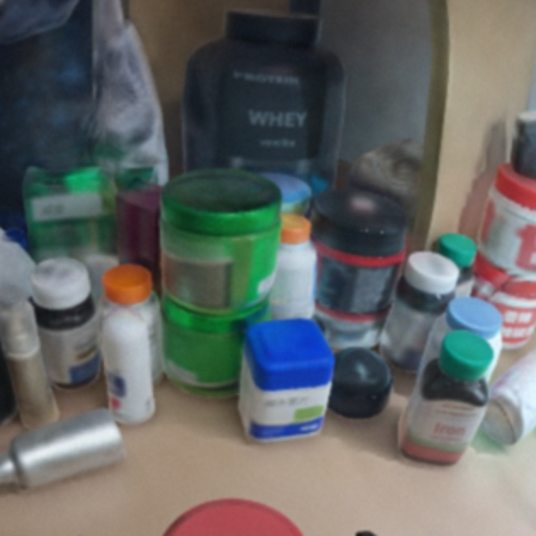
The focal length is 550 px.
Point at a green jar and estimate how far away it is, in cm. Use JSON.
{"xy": [220, 237], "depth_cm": 39.4}
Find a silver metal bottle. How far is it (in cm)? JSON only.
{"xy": [63, 441], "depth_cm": 39.3}
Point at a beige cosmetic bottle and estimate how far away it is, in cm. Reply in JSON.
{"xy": [12, 325], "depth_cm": 37.8}
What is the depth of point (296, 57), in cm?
54.4
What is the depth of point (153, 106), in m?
0.592
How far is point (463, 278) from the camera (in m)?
0.526
